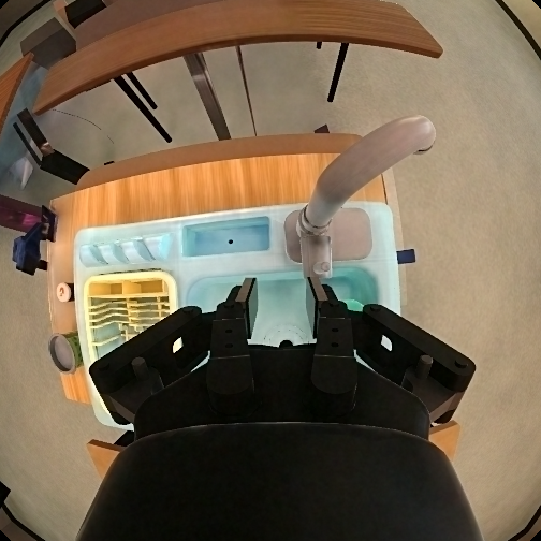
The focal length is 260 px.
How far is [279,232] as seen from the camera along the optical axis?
0.852 feet

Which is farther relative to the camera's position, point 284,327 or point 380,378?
point 284,327

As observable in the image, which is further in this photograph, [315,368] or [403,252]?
[403,252]

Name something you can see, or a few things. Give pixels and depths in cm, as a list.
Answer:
- yellow dish rack [148, 287]: 29.9 cm
- gray toy faucet knob [317, 267]: 19.0 cm
- gray toy faucet spout [338, 183]: 11.2 cm
- blue clamp [28, 246]: 29.6 cm

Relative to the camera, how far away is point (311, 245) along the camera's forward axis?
0.683 feet

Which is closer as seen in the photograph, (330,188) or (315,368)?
(315,368)

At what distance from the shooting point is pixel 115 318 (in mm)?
312

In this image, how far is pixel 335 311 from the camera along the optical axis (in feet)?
0.356

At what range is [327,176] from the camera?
0.115m

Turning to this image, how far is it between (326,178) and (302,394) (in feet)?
0.312

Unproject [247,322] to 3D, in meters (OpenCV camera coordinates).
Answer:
(-0.012, 0.026, 0.128)

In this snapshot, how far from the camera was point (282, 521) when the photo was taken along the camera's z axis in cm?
1.6

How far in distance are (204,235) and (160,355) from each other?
0.228 m

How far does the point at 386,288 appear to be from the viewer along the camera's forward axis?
25.4 cm

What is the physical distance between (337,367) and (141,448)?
5.1cm

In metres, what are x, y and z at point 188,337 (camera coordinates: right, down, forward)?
(-0.037, 0.030, 0.110)

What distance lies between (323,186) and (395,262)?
175mm

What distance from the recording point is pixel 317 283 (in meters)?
0.143
